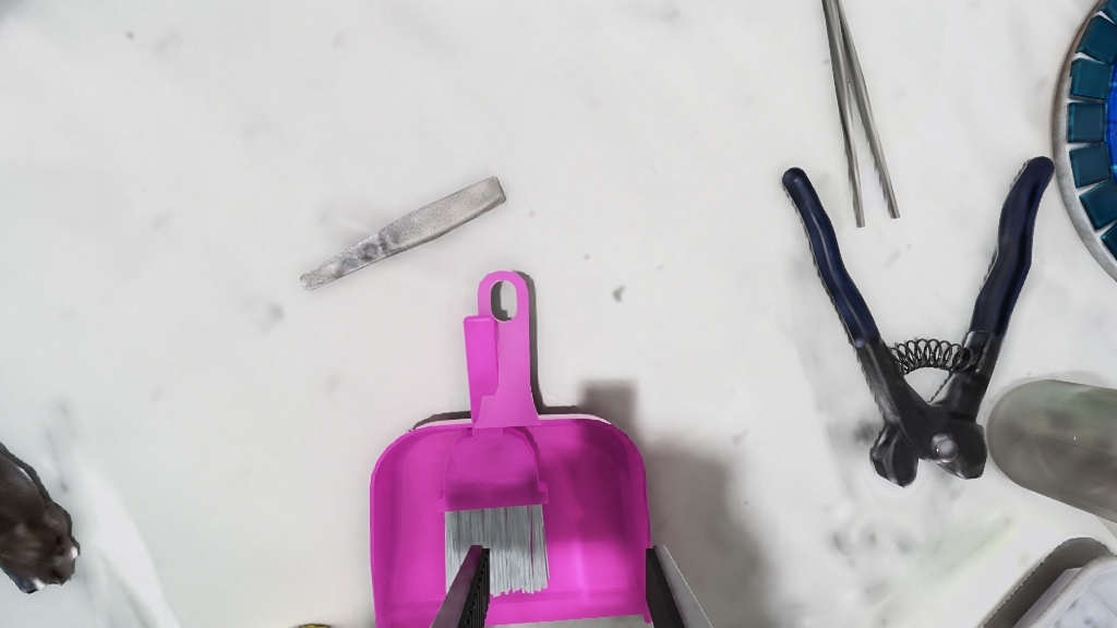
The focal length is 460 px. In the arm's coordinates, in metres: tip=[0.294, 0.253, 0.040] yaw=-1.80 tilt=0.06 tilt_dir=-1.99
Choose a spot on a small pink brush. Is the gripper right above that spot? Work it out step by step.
Small pink brush: at (500, 453)
Where the gripper would land: (559, 509)
Offset right in the image ~ -0.029 m
Offset up in the image ~ 0.034 m
Image right, in the arm's axes = (cos(yaw), sin(yaw)) = (cos(-1.80), sin(-1.80)) = (-0.227, -0.974)
Image up, in the arm's axes = (-sin(yaw), cos(yaw)) = (0.974, -0.227)
Move = offset right * image right + offset up * image up = -0.029 * (-0.227, -0.974) + 0.034 * (0.974, -0.227) = (0.040, 0.021) m
Goal = tip + move = (0.294, 0.253) + (0.040, 0.021) = (0.334, 0.274) m
Length of the move = sqrt(0.040**2 + 0.021**2) = 0.045 m
Lined up (within 0.02 m)? 0.045 >= 0.02, so no
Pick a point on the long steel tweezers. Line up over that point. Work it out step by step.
Long steel tweezers: at (841, 34)
Where the gripper would land: (559, 509)
Offset right in the image ~ 0.138 m
Offset up in the image ~ 0.236 m
Image right, in the arm's axes = (cos(yaw), sin(yaw)) = (cos(-1.80), sin(-1.80)) = (-0.227, -0.974)
Image up, in the arm's axes = (-sin(yaw), cos(yaw)) = (0.974, -0.227)
Move = offset right * image right + offset up * image up = 0.138 * (-0.227, -0.974) + 0.236 * (0.974, -0.227) = (0.199, -0.188) m
Goal = tip + move = (0.294, 0.253) + (0.199, -0.188) = (0.493, 0.065) m
Length of the move = sqrt(0.199**2 + (-0.188)**2) = 0.274 m
Lined up before moving (within 0.02 m)? 0.274 >= 0.02, so no
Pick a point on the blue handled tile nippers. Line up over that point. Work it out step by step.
Blue handled tile nippers: at (936, 429)
Where the gripper would land: (559, 509)
Offset right in the image ~ 0.189 m
Offset up in the image ~ 0.040 m
Image right, in the arm's axes = (cos(yaw), sin(yaw)) = (cos(-1.80), sin(-1.80)) = (-0.227, -0.974)
Image up, in the arm's axes = (-sin(yaw), cos(yaw)) = (0.974, -0.227)
Move = offset right * image right + offset up * image up = 0.189 * (-0.227, -0.974) + 0.040 * (0.974, -0.227) = (-0.004, -0.193) m
Goal = tip + move = (0.294, 0.253) + (-0.004, -0.193) = (0.290, 0.060) m
Length of the move = sqrt((-0.004)**2 + (-0.193)**2) = 0.193 m
Lined up before moving (within 0.02 m)? 0.193 >= 0.02, so no
